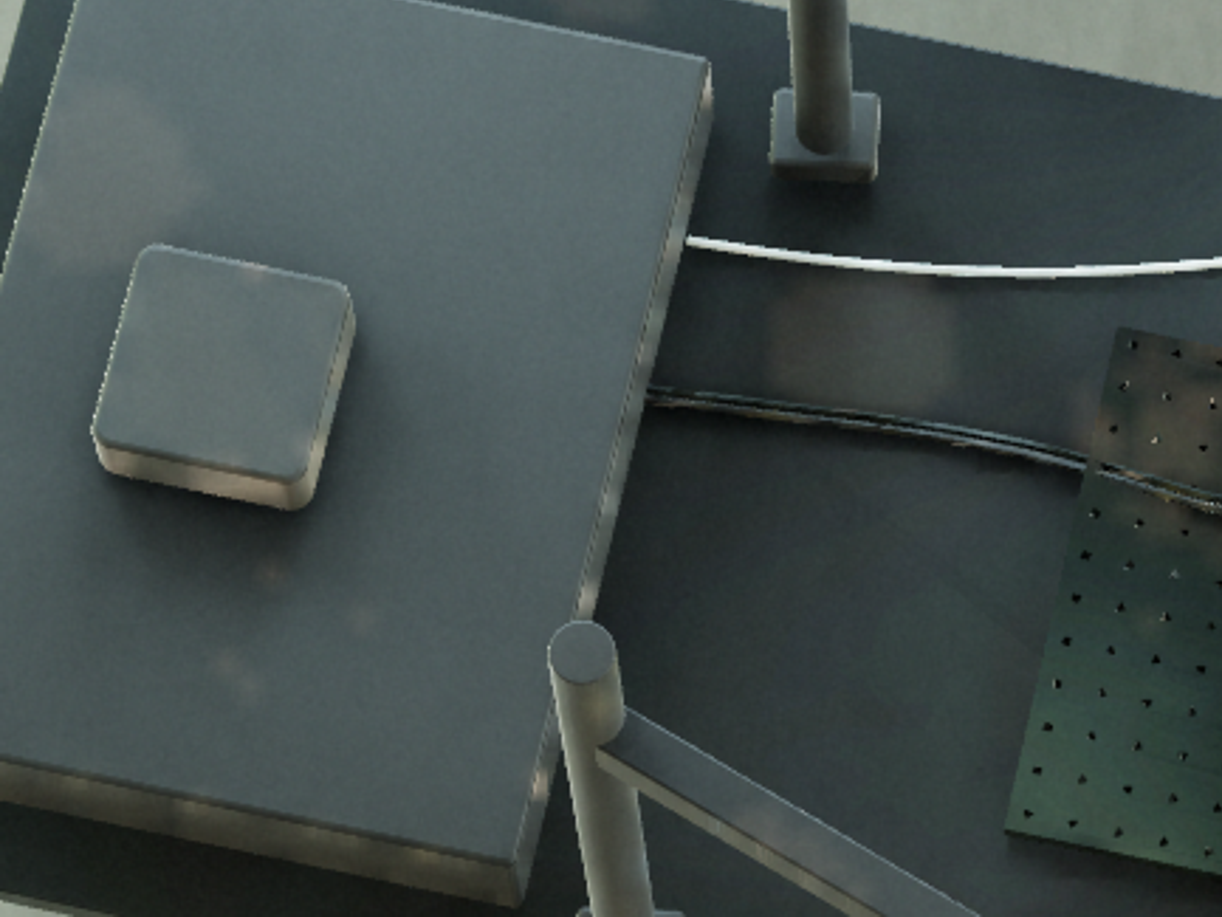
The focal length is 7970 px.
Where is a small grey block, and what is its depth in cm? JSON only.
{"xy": [187, 359], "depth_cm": 432.9}
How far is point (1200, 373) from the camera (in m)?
4.472
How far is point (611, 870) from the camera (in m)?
4.138
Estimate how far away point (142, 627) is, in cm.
433.1
